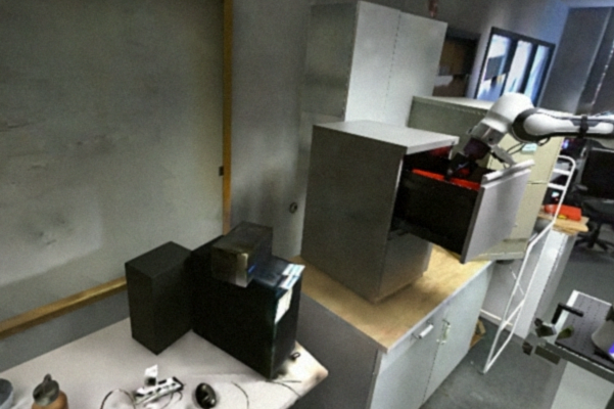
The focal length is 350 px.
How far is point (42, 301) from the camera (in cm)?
133.7
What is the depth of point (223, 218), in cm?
183.7
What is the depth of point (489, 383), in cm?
220.6
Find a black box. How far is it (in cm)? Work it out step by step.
Position in the image: (156, 284)
Edges: (157, 247), (159, 353)
Span in pixels = sqrt((159 - 157)**2 + (353 - 247)**2) = 106 px
True span ~ 41.0 cm
Depth = focal length * true span / span in pixels = 350 * 41.0 / 106 = 135.4 cm
